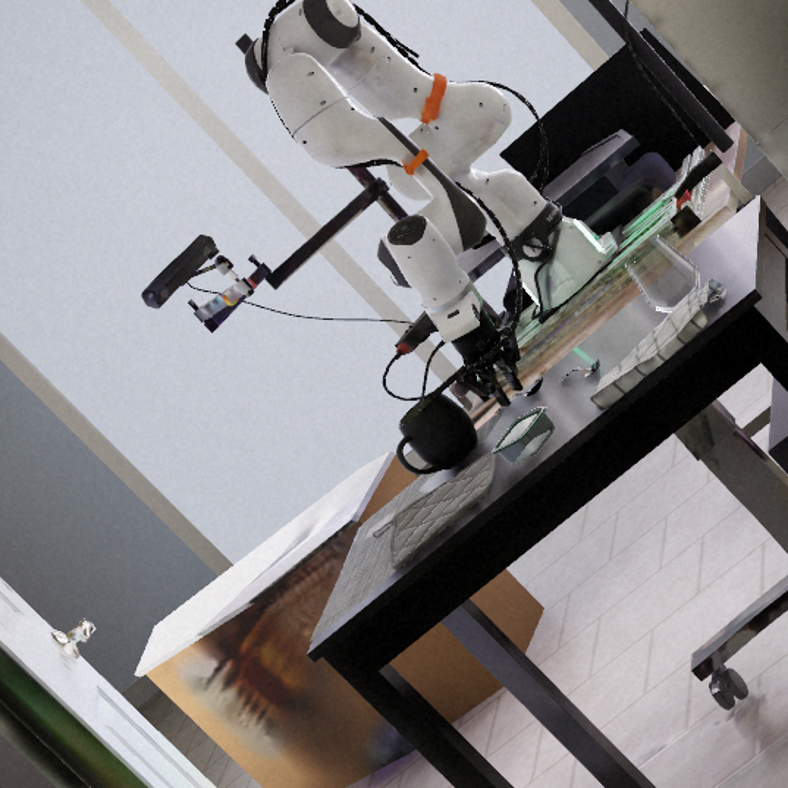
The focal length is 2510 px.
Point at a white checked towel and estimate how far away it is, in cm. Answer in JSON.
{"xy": [678, 332], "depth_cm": 362.5}
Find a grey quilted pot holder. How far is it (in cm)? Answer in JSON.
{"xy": [420, 531], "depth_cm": 384.3}
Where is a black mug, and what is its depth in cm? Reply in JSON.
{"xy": [438, 427], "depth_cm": 406.7}
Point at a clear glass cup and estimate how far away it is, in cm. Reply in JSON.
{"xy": [658, 258], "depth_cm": 375.2}
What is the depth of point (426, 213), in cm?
406.3
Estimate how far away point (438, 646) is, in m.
5.702
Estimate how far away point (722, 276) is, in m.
3.781
